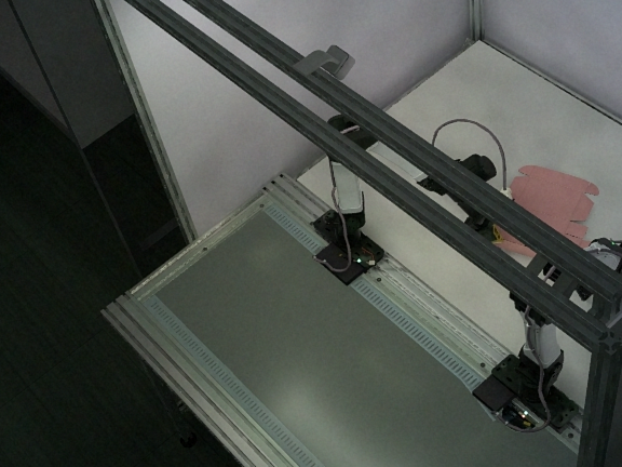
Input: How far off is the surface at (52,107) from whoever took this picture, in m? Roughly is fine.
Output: ~3.1 meters
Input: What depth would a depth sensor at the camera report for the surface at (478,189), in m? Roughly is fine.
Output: ~1.5 meters
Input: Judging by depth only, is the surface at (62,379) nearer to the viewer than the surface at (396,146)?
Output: no
